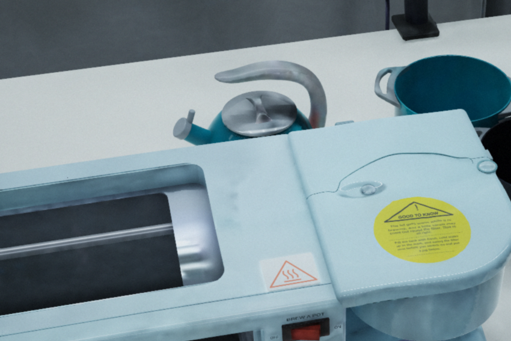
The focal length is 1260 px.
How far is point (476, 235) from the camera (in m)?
0.841
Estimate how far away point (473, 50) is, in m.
1.389
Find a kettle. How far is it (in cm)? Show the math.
Position in the image: (267, 114)
Opposite edges: (221, 113), (296, 113)
Size in pixels = 296 - 221 = 75 px
Physical size ≈ 7.1 cm
Distance from the camera = focal length · physical size / size in pixels = 1260 · 7.1 / 75 = 119.3 cm
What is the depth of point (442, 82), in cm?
125.6
